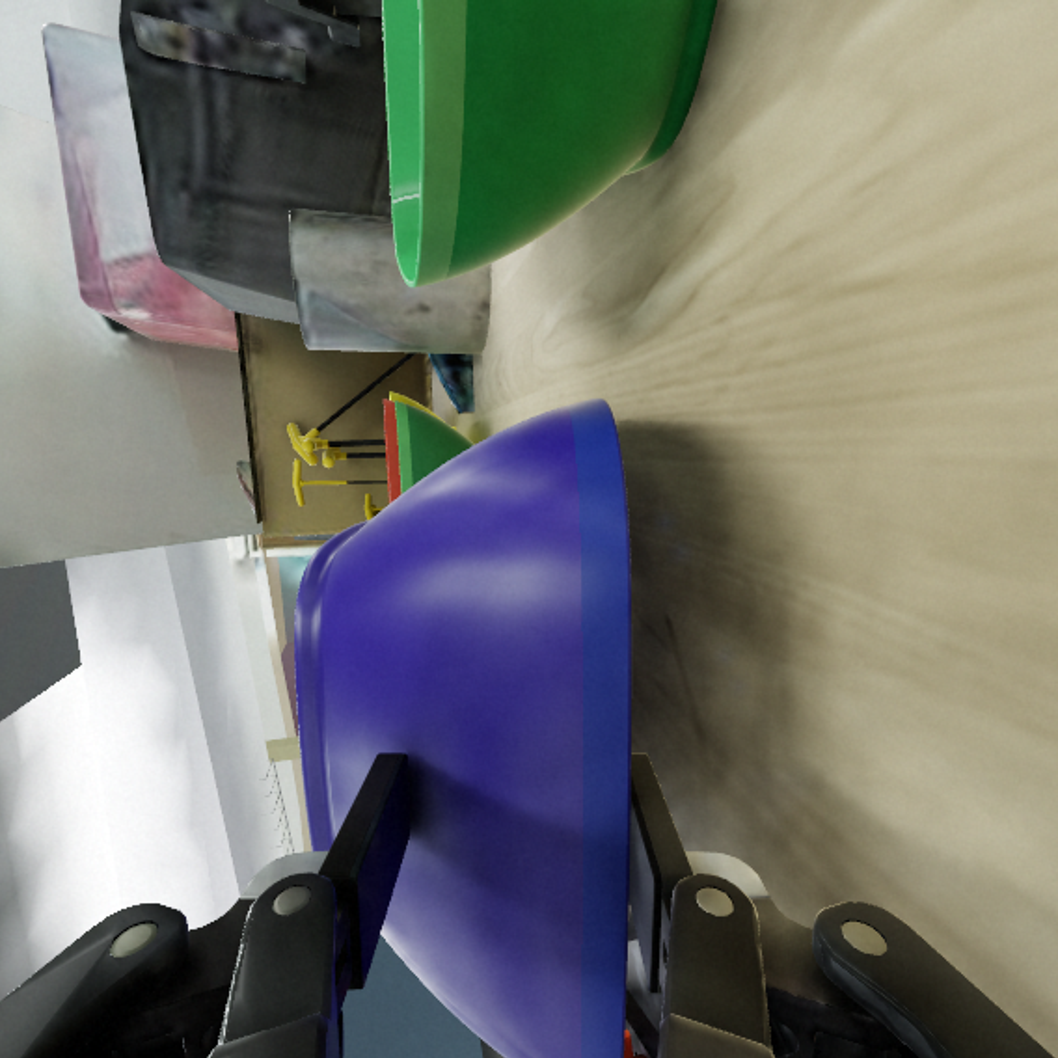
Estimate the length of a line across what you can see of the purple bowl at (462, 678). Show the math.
Real size ≈ 14.0 cm
Opposite edges: (462, 453), (462, 1022)
Size in pixels = 1022 - 453 = 569 px
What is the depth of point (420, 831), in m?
0.122
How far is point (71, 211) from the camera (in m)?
0.855
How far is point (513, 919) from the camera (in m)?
0.113
